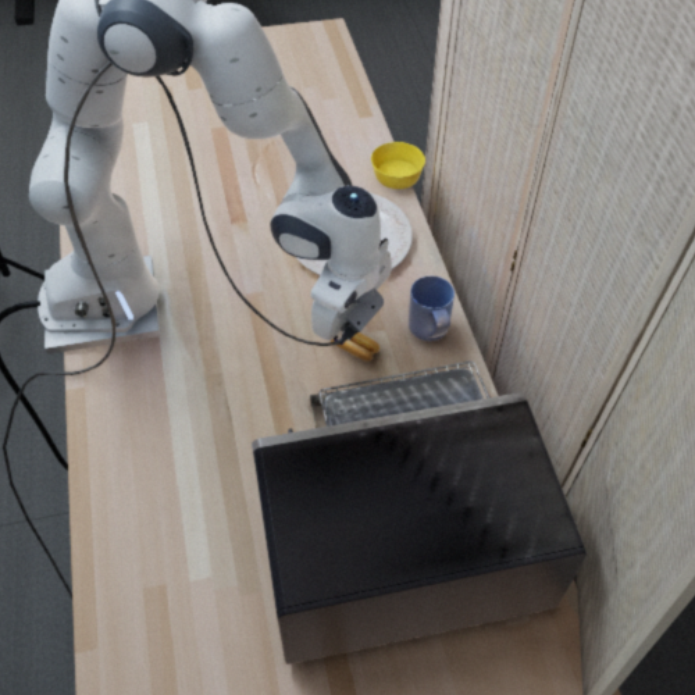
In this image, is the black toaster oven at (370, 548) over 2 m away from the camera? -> no
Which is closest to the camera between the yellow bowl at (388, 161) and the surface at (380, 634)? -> the surface at (380, 634)
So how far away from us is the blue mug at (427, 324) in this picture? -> approximately 1.55 m
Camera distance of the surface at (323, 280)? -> approximately 1.39 m
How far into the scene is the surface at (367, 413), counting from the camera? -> approximately 1.35 m
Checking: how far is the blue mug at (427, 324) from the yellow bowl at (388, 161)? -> approximately 0.53 m
